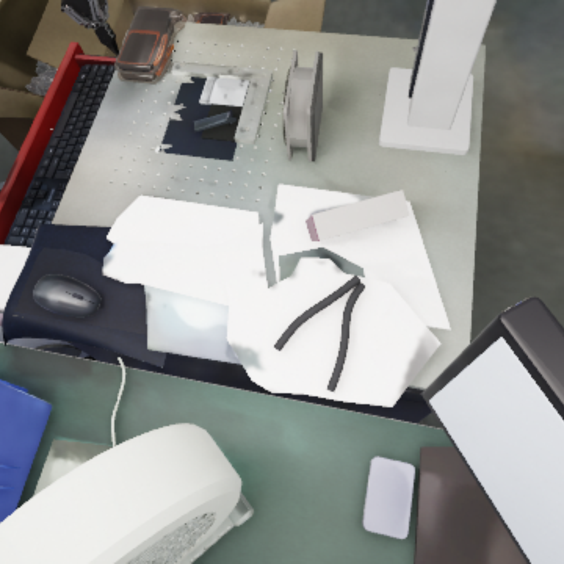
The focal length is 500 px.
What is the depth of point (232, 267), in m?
0.733
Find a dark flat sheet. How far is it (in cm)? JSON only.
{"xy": [253, 91], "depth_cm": 87.1}
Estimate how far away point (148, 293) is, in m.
0.739
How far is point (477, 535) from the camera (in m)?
0.612
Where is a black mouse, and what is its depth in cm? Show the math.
Pixel: (71, 303)
Edges: (37, 282), (96, 311)
Span in the image = √((96 - 37)² + (311 - 282)²) = 66 px
Real span ≈ 9.5 cm
Distance from the camera = focal length × real span / span in the image = 500 × 9.5 / 66 = 72.0 cm
